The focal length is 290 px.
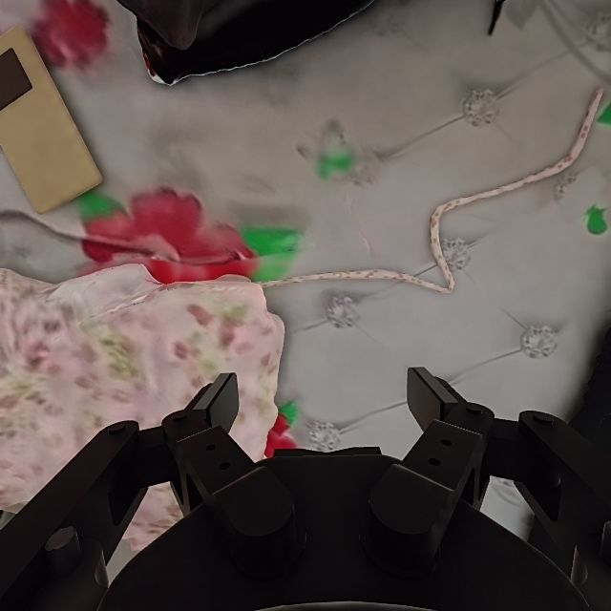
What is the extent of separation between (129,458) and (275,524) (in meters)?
0.066

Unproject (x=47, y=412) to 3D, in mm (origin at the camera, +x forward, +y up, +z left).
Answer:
(246, -92, 221)

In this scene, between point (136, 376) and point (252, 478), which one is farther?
point (136, 376)

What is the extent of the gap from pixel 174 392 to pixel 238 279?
105 mm

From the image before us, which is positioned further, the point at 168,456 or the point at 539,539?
the point at 539,539

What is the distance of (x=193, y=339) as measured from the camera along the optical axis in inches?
8.78

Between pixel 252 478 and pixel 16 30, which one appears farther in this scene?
pixel 16 30

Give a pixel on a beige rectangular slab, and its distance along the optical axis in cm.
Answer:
(36, 157), 27.3 cm

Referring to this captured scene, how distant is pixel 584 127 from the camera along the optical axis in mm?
235

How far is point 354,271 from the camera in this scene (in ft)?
0.859

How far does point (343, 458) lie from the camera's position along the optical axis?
0.258 ft

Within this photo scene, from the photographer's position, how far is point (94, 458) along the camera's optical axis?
0.081 meters

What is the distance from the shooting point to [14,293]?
0.870 feet

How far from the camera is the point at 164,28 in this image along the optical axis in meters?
0.192

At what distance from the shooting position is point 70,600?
2.12 inches

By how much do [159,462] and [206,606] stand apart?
0.058m

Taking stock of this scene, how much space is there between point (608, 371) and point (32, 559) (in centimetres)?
35.0

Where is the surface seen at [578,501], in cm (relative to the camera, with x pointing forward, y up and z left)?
(6.8, -4.7, -6.5)
